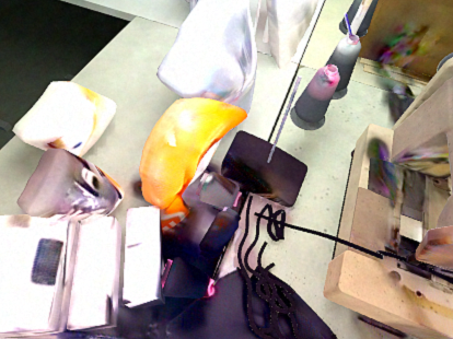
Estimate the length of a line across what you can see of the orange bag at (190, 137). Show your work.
Real size ≈ 27.8 cm
Edge pixels: (150, 203), (214, 99)
Size in the image = √((214 - 150)² + (203 - 99)²) = 122 px
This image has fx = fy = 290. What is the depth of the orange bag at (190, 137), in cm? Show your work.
Distance = focal length × real size / size in the image = 290 × 27.8 / 122 = 66.1 cm
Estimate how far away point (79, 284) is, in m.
0.58
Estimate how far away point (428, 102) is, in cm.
67.4
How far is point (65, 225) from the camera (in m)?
0.60
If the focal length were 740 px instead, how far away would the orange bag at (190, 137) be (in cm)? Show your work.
Distance = focal length × real size / size in the image = 740 × 27.8 / 122 = 168.6 cm
